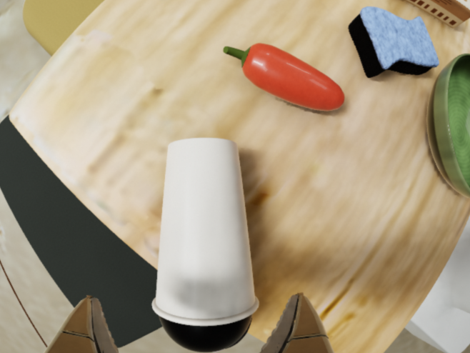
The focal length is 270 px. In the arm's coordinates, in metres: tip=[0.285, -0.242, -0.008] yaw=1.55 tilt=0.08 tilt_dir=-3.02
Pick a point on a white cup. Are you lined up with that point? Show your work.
White cup: pixel (199, 186)
Where the gripper would land: (196, 279)
Offset right in the picture ~ 0.002 m
Offset up in the picture ~ 0.069 m
Picture right, in the arm's axes = (cos(yaw), sin(yaw)) = (cos(1.55), sin(1.55)) = (0.021, 1.000)
Picture up, in the arm's axes = (-sin(yaw), cos(yaw)) = (-1.000, 0.021)
Move = offset right * picture right + offset up * picture up = 0.002 * (0.021, 1.000) + 0.069 * (-1.000, 0.021) = (-0.069, 0.003) m
Target = tip + move = (0.285, -0.242) + (-0.069, 0.003) = (0.216, -0.239) m
Length of the move = sqrt((-0.069)**2 + 0.003**2) = 0.069 m
Lined up (within 0.02 m)? 0.069 >= 0.02, so no
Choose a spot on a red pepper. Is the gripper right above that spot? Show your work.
Red pepper: pixel (323, 91)
Where the gripper would land: (196, 279)
Offset right in the picture ~ 0.119 m
Offset up in the picture ~ 0.156 m
Picture right, in the arm's axes = (cos(yaw), sin(yaw)) = (cos(1.55), sin(1.55)) = (0.021, 1.000)
Picture up, in the arm's axes = (-sin(yaw), cos(yaw)) = (-1.000, 0.021)
Move = offset right * picture right + offset up * picture up = 0.119 * (0.021, 1.000) + 0.156 * (-1.000, 0.021) = (-0.154, 0.122) m
Target = tip + move = (0.285, -0.242) + (-0.154, 0.122) = (0.131, -0.120) m
Length of the move = sqrt((-0.154)**2 + 0.122**2) = 0.196 m
Lined up (within 0.02 m)? 0.196 >= 0.02, so no
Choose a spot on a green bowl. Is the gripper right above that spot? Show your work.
Green bowl: pixel (456, 101)
Where the gripper would land: (196, 279)
Offset right in the picture ~ 0.356 m
Offset up in the picture ~ 0.163 m
Picture right, in the arm's axes = (cos(yaw), sin(yaw)) = (cos(1.55), sin(1.55)) = (0.021, 1.000)
Picture up, in the arm's axes = (-sin(yaw), cos(yaw)) = (-1.000, 0.021)
Move = offset right * picture right + offset up * picture up = 0.356 * (0.021, 1.000) + 0.163 * (-1.000, 0.021) = (-0.156, 0.359) m
Target = tip + move = (0.285, -0.242) + (-0.156, 0.359) = (0.129, 0.117) m
Length of the move = sqrt((-0.156)**2 + 0.359**2) = 0.391 m
Lined up (within 0.02 m)? 0.391 >= 0.02, so no
